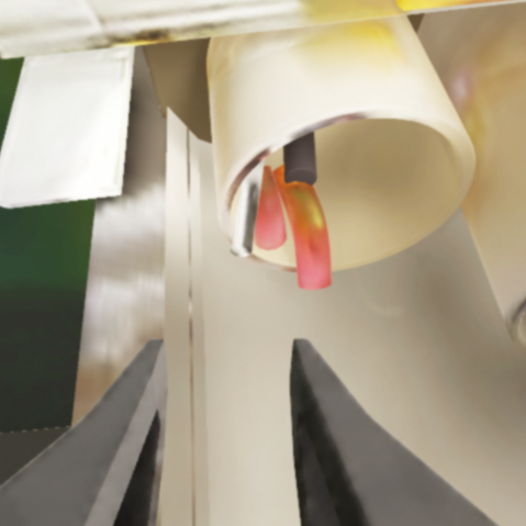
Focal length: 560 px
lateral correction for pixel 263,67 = right
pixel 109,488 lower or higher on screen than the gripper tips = lower
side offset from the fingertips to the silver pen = right: 0.004 m
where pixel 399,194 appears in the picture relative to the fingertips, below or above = above
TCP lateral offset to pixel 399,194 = right: 0.068 m
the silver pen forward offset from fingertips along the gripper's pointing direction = 0.055 m
